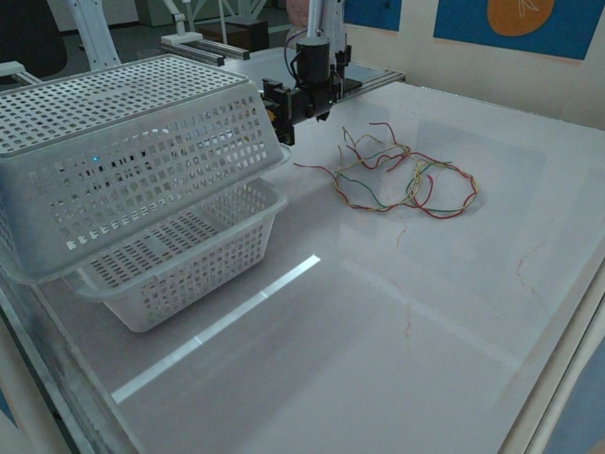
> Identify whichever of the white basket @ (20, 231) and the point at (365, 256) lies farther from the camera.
point at (365, 256)
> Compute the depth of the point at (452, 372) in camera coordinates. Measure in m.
0.421
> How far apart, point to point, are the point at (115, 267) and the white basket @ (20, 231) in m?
0.216
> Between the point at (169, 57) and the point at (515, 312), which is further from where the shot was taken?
point at (169, 57)
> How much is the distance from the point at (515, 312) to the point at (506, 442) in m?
0.170
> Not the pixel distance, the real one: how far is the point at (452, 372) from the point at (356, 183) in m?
0.409
